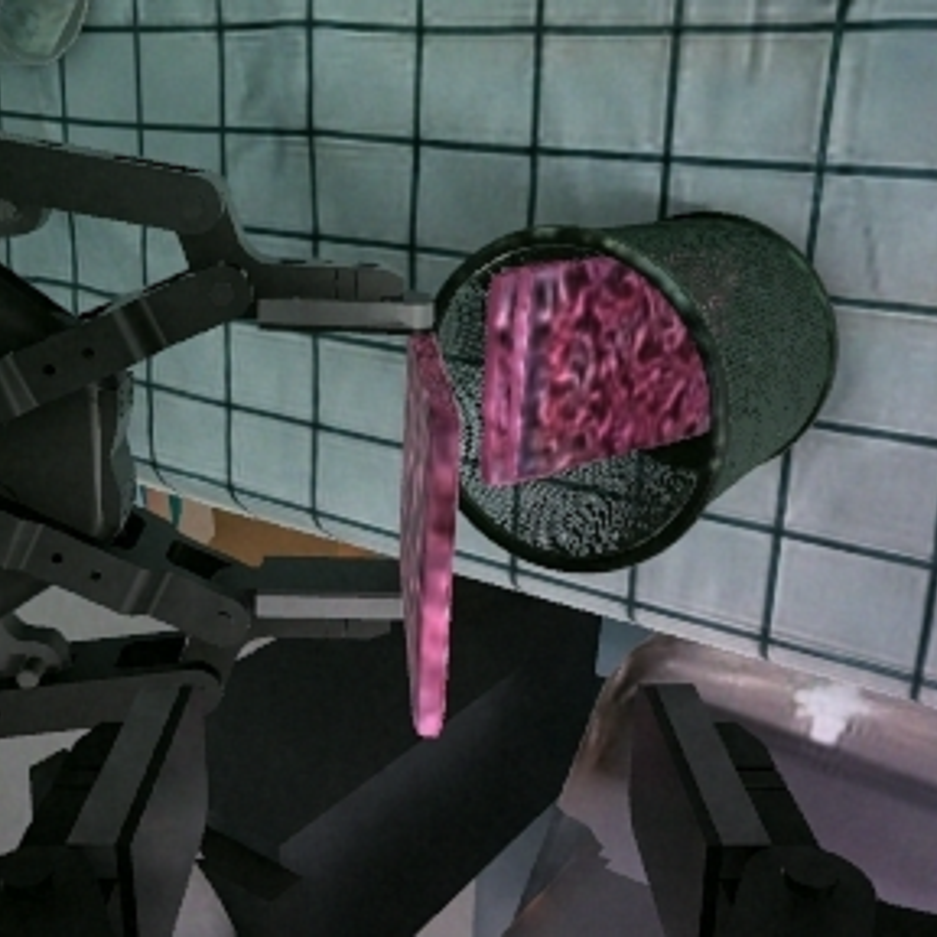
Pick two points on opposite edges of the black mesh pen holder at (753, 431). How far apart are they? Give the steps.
Physical size ~ 8.4 cm
Opposite edges: (626, 224), (655, 556)
Size in pixels = sqrt((655 - 626)**2 + (556 - 224)**2) = 333 px
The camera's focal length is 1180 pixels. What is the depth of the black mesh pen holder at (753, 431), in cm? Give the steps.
Distance = focal length * physical size / size in pixels = 1180 * 8.4 / 333 = 29.8 cm
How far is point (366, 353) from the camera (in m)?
0.459
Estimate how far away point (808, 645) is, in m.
0.383
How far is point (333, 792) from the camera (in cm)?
60.8
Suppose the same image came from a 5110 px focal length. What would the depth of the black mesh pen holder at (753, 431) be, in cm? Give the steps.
Distance = focal length * physical size / size in pixels = 5110 * 8.4 / 333 = 128.9 cm
